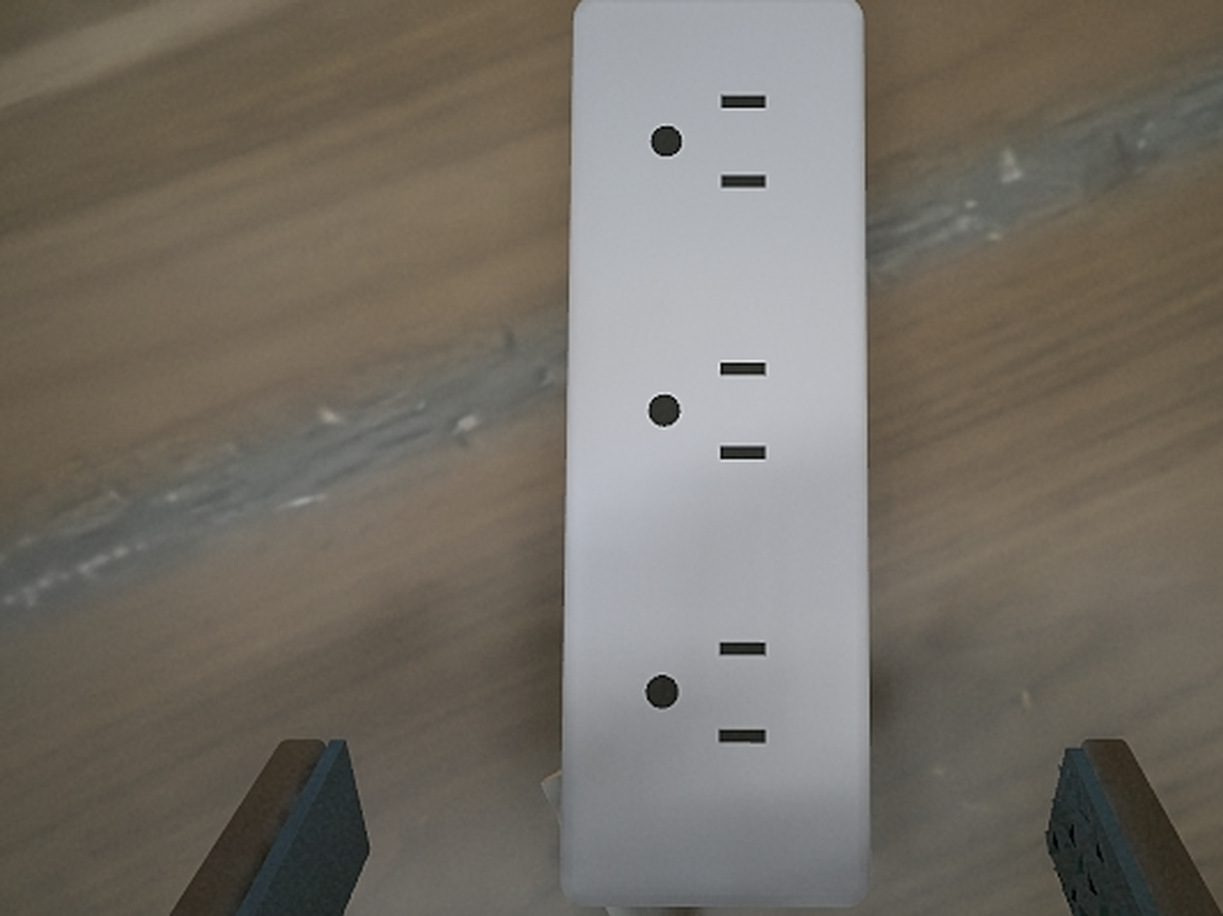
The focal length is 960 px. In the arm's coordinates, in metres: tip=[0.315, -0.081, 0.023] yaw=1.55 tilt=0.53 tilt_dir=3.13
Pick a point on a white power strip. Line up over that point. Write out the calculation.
White power strip: pixel (689, 113)
Spot straight below the gripper: (706, 774)
Offset right in the image ≈ -0.003 m
Offset up in the image ≈ 0.101 m
Image right, in the arm's axes = (cos(yaw), sin(yaw)) = (cos(1.55), sin(1.55)) = (0.021, 1.000)
Image up, in the arm's axes = (-sin(yaw), cos(yaw)) = (-1.000, 0.021)
Move = offset right × image right + offset up × image up = -0.003 × (0.021, 1.000) + 0.101 × (-1.000, 0.021) = (-0.101, -0.001) m
Target = tip + move = (0.315, -0.081) + (-0.101, -0.001) = (0.214, -0.082) m
Distance to move = √((-0.101)² + (-0.001)²) = 0.101 m
Lined up to begin with (within 0.02 m)? 0.101 ≥ 0.02, so no
